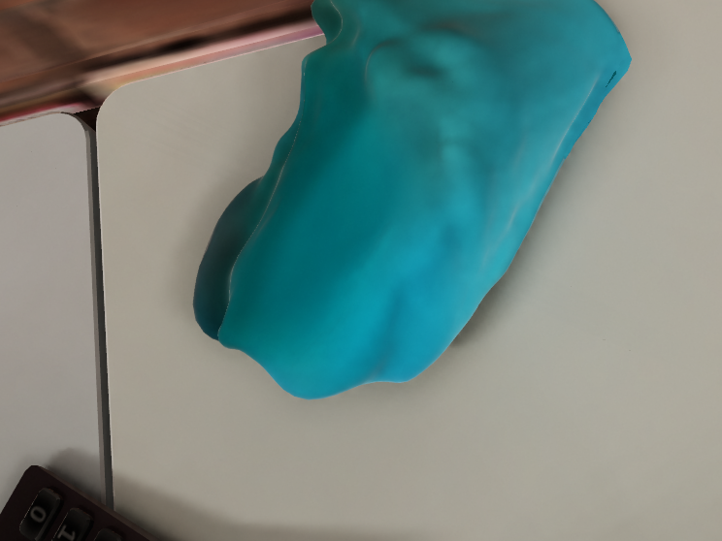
Question: what depth is pixel (22,445) at
Answer: 47 cm.

Question: depth check: pixel (421,252) vs pixel (96,482), which is farther
Answer: Pixel (96,482).

Question: From where this photo was taken, how far away is pixel (122,340)?
Answer: 47 cm.

Question: I need to know: is pixel (293,213) over 20 cm from the camera?
Answer: Yes.

Question: does pixel (302,496) exceed 20 cm in distance from the camera
Answer: Yes.

Question: Could you estimate how far pixel (45,306) is from the camera?
Answer: 49 cm.

